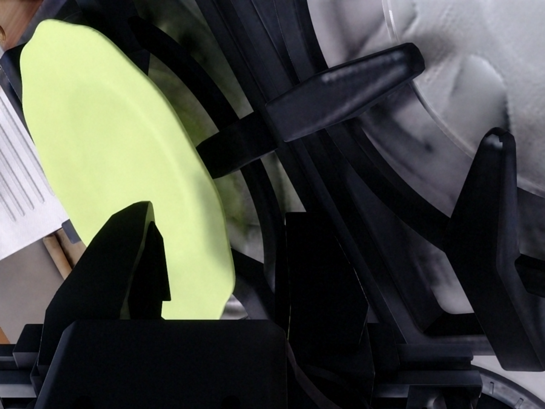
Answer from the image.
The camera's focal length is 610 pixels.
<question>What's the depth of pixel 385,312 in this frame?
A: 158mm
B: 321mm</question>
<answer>A</answer>
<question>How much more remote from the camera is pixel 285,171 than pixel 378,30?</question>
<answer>24mm</answer>
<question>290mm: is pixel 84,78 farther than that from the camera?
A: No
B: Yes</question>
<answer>A</answer>
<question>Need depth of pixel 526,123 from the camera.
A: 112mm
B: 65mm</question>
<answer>A</answer>
